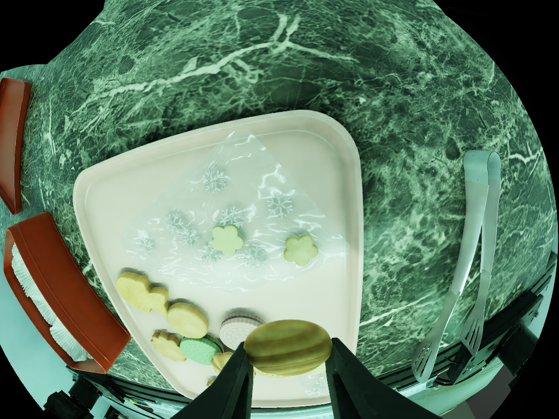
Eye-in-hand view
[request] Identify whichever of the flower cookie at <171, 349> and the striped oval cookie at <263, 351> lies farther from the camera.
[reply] It's the flower cookie.
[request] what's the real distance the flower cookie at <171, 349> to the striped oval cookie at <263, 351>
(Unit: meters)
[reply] Straight line: 0.156 m.
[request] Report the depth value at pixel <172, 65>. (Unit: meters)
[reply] The depth is 0.106 m.
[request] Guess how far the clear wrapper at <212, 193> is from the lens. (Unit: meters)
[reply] Depth: 0.123 m.
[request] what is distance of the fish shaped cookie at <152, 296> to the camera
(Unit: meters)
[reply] The camera is 0.140 m from the fish shaped cookie at <152, 296>.
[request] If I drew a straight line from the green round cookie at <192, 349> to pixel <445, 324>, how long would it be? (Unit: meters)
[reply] It comes to 0.229 m.
